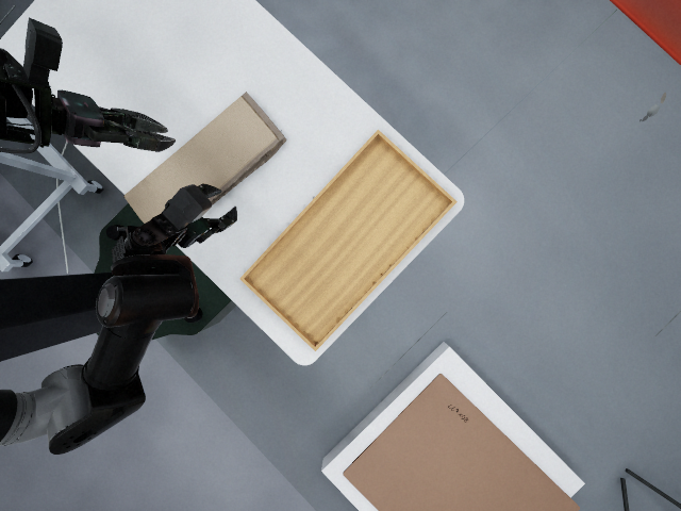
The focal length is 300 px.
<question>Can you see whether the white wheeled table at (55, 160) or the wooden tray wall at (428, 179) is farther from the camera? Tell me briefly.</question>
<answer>the white wheeled table</answer>
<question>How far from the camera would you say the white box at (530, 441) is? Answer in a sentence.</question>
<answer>The camera is 139 cm from the white box at (530, 441).</answer>
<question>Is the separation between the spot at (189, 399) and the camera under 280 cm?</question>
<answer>yep</answer>
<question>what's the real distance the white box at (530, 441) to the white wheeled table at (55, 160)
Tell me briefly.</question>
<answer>Just about 266 cm.</answer>
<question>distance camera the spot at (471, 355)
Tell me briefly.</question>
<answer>Somewhere near 150 cm.</answer>
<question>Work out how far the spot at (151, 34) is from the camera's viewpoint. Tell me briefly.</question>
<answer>Roughly 77 cm.</answer>
